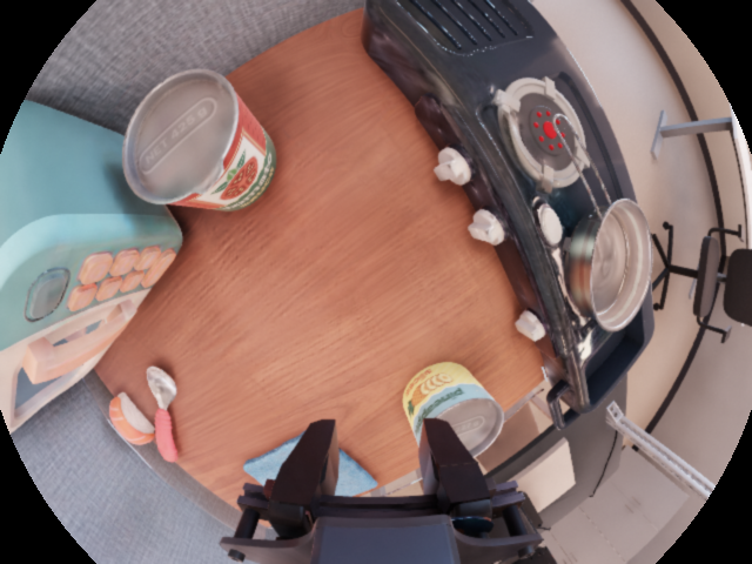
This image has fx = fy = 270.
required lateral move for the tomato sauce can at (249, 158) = left
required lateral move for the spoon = left
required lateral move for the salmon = left
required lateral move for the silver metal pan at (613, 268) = right
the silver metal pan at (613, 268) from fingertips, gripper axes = right by 0.195 m / up by 0.068 m / forward by 0.072 m
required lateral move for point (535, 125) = right
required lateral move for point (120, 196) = left
